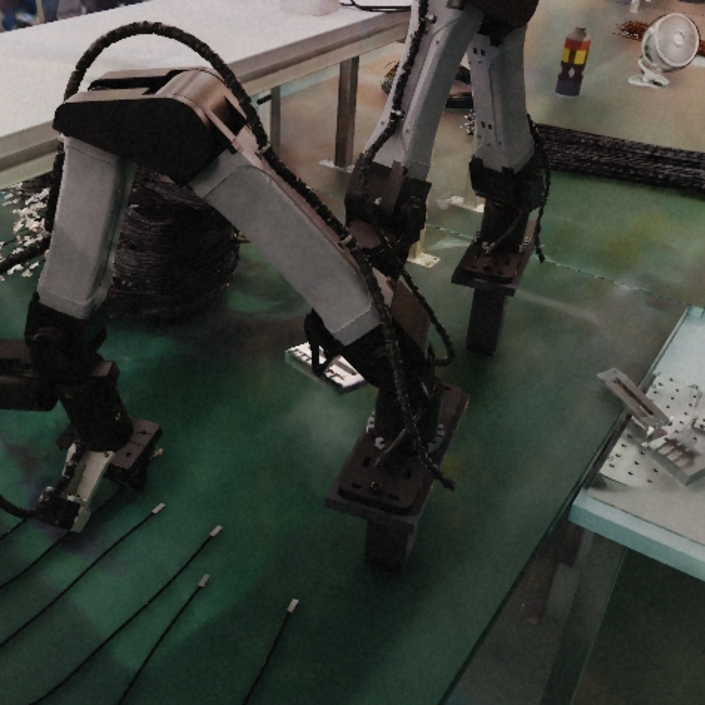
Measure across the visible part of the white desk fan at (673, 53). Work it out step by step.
Physical span ≈ 15.5 cm
Edge pixels: (641, 43), (692, 60)
Span in pixels = √((692 - 641)² + (60 - 43)²) = 54 px
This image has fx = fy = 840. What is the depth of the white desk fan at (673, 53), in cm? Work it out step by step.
Depth = focal length × physical span / span in pixels = 840 × 15.5 / 54 = 241.1 cm
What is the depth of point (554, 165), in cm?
186.3
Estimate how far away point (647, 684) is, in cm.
147.7
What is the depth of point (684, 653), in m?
1.399
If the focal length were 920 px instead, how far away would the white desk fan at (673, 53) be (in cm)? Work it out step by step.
Depth = focal length × physical span / span in pixels = 920 × 15.5 / 54 = 264.1 cm
